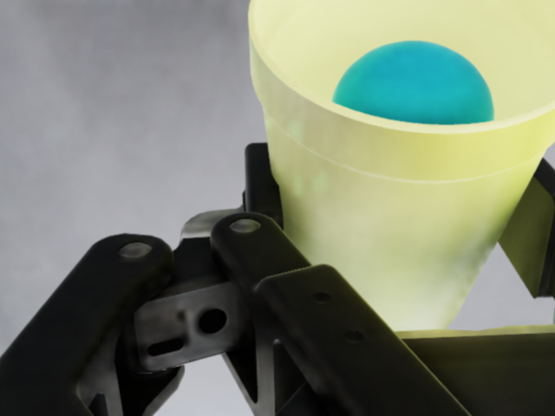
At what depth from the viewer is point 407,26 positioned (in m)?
0.16

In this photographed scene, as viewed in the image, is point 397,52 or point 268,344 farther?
point 397,52

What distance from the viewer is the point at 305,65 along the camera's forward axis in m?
0.15

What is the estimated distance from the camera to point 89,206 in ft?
0.91

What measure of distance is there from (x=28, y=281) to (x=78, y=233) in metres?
0.04

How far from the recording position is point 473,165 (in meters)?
0.11

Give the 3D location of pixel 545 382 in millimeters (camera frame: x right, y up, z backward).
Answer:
(33, -22, -90)

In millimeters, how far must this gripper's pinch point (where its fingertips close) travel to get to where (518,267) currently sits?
40

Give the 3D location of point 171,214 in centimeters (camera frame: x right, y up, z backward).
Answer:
(-4.2, -0.3, -28.3)

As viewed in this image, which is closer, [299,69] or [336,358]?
[336,358]

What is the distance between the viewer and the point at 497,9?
145 mm

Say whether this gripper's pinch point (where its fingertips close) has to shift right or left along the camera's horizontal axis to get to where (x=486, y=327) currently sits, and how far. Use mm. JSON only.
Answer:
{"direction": "right", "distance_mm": 75}

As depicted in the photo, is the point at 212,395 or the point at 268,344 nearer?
the point at 268,344

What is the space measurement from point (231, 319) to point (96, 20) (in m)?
0.14

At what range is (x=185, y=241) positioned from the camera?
5.09 inches

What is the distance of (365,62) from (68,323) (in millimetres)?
72

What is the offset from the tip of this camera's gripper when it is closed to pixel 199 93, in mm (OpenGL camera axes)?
(-50, 31, -77)

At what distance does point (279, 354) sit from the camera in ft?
0.33

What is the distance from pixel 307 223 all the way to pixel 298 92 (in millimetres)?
34

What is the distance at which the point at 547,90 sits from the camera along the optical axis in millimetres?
137

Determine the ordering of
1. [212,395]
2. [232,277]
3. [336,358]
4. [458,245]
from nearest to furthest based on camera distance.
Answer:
[336,358] → [232,277] → [458,245] → [212,395]

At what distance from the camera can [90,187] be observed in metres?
0.27

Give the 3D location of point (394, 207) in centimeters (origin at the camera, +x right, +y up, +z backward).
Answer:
(2.0, 0.0, -12.2)

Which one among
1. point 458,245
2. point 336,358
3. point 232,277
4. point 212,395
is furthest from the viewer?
point 212,395

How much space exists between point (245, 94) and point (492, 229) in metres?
0.13

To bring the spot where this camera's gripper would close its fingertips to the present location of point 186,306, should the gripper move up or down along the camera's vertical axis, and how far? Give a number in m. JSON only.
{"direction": "down", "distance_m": 0.025}

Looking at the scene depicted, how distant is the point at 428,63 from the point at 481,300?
22.2 centimetres
